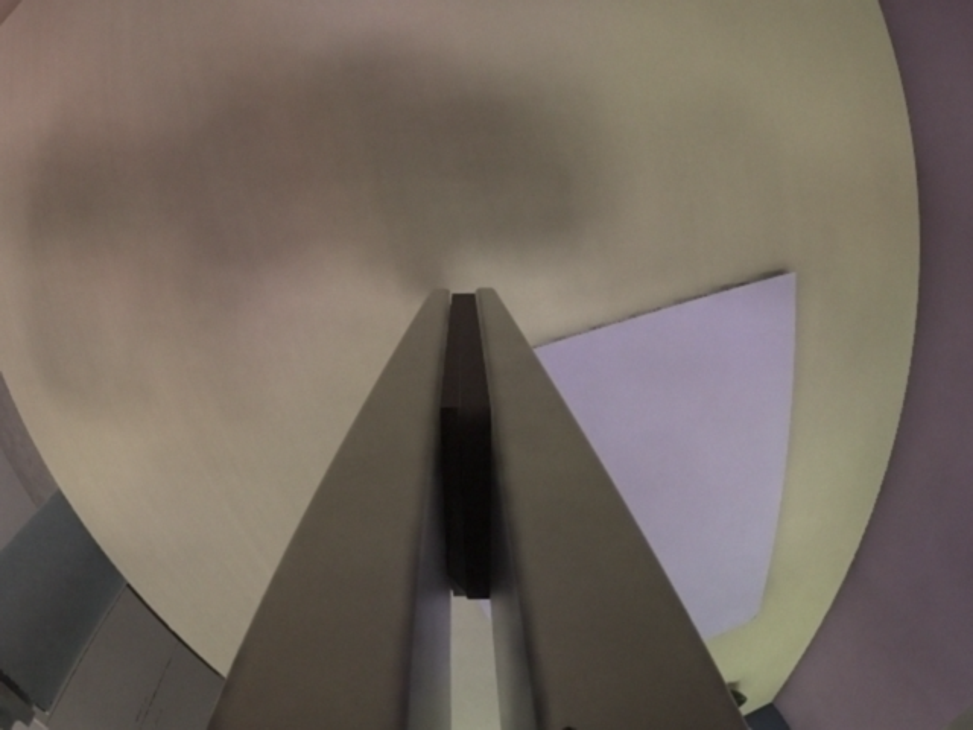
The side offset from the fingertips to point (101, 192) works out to 16.8 centimetres to the left.
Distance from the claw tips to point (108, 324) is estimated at 18.9 centimetres.
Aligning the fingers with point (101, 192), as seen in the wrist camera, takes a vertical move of 6.0 centimetres up.
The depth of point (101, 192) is 12.4 centimetres.
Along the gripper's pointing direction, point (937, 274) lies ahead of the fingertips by 5.7 centimetres.
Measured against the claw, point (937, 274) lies right.
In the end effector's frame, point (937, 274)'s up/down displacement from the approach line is 2.9 centimetres up.
